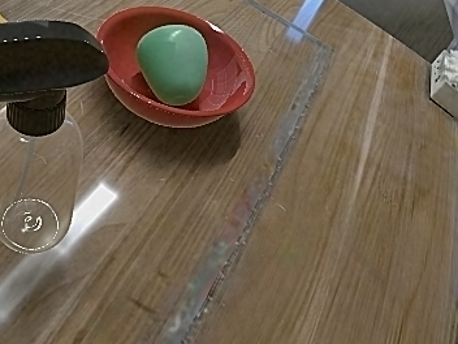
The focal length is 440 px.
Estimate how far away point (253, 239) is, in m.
0.375
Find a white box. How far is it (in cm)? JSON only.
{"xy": [444, 98], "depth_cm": 66.0}
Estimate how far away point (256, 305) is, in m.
0.334
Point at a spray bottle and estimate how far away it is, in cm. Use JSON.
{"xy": [43, 167], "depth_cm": 22.1}
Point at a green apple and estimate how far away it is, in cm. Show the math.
Location: (160, 61)
Opposite edges: (158, 27), (194, 98)
Span in the image = sqrt((194 - 158)^2 + (98 - 27)^2) = 80 px
Physical span ≈ 7.6 cm
Distance = focal length * physical span / span in the image = 440 * 7.6 / 80 = 41.8 cm
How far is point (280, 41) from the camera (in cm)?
61.0
